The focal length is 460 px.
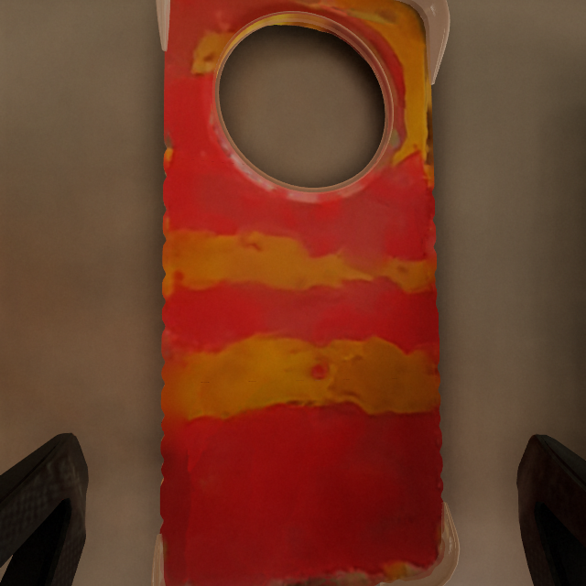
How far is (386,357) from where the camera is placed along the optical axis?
4.88 inches

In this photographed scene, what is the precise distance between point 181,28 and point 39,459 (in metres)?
0.10

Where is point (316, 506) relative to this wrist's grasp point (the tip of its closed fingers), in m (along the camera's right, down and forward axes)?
(0.005, 0.020, 0.023)

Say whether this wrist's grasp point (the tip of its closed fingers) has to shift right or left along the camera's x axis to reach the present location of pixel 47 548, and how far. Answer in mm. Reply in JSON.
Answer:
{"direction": "left", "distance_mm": 46}

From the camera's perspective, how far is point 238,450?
11.3cm

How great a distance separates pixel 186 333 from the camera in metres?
0.11

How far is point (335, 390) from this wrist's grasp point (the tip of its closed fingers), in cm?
2.9

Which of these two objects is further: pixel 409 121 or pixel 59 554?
pixel 409 121

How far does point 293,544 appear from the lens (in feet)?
0.38

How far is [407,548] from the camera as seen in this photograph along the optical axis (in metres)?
0.12

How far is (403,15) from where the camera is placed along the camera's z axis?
13.3 centimetres

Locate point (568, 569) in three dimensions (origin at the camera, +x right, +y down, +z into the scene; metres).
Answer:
(0.049, 0.049, 0.081)

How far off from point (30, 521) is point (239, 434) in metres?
0.05

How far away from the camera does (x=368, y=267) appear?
12.5cm

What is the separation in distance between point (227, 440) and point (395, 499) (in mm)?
48

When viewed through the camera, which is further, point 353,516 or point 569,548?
point 353,516

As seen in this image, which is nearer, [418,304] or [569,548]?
[569,548]

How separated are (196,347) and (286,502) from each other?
4.5cm

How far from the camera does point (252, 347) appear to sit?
0.380 ft

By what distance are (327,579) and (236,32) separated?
14.3cm

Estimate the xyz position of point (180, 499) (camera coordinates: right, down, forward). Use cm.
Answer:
(-2.7, 4.9, 10.9)

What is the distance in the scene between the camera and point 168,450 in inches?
4.31

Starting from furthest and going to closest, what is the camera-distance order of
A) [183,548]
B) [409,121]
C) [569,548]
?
[409,121]
[183,548]
[569,548]

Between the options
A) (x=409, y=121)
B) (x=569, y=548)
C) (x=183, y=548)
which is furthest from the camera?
(x=409, y=121)

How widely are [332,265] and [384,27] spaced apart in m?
0.07

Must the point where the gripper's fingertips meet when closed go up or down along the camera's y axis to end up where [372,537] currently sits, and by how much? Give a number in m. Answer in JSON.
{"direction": "down", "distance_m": 0.030}

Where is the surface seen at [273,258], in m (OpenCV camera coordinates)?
(-0.005, -0.009, 0.119)
